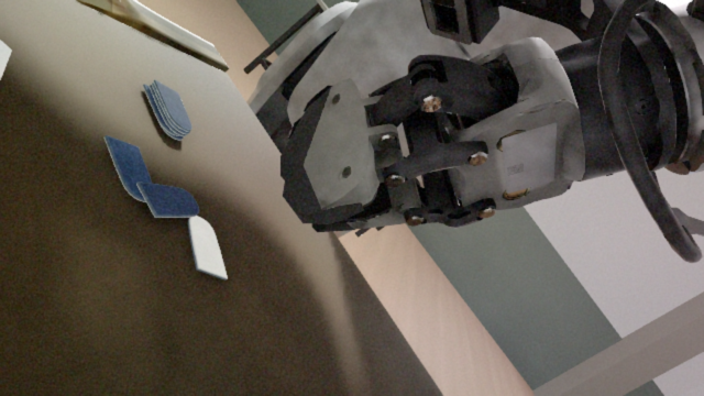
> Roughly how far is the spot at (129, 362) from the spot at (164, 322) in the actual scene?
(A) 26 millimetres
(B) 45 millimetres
A
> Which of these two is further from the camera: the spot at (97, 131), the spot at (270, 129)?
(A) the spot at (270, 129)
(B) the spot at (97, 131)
A
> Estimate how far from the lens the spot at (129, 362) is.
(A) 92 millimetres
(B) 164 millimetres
B
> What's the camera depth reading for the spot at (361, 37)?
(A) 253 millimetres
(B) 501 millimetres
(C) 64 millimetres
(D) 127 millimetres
B
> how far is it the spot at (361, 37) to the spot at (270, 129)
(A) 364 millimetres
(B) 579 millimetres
A
